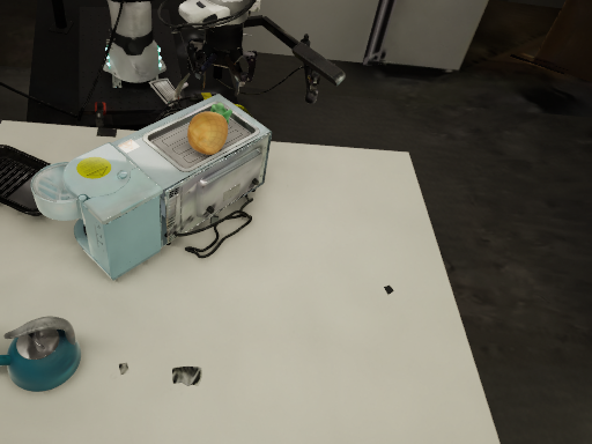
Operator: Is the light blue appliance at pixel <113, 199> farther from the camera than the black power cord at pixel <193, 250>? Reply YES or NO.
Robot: NO
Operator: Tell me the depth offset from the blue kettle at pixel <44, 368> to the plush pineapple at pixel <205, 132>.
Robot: 0.163 metres
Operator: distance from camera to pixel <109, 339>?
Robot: 1.057 metres
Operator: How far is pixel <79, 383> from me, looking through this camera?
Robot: 0.991 metres
